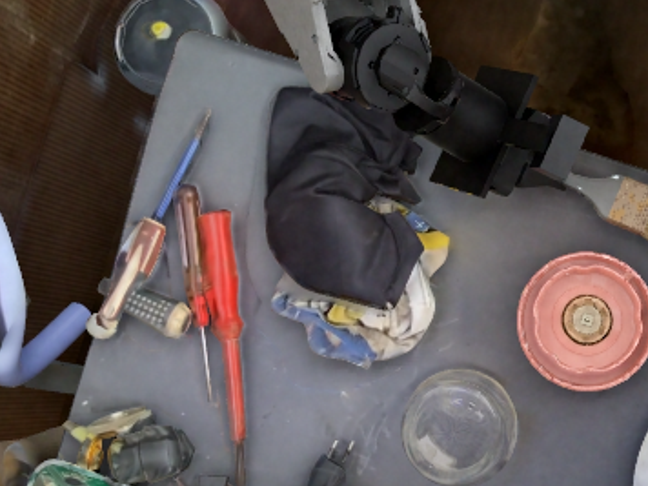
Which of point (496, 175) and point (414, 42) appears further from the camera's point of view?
point (496, 175)

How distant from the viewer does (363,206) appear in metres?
1.071

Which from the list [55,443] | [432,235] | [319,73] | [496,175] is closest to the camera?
[319,73]

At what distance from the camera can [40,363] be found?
138.0cm

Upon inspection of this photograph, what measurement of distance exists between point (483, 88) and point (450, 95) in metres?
0.057

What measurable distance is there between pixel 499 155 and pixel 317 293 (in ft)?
0.623

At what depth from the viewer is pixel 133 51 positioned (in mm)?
1437

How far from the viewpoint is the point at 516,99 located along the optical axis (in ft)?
3.326

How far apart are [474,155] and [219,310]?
25.9cm

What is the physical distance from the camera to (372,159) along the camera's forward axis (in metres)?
1.110

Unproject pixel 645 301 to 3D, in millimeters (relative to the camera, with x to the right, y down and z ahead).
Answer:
(257, 47, 1060)

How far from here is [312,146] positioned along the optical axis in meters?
1.113

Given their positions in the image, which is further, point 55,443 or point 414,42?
point 55,443

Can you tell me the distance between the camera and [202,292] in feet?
3.722

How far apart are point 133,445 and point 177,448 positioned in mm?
36

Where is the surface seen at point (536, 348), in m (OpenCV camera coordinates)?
(0.170, 0.085, 1.071)

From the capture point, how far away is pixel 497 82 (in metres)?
1.037
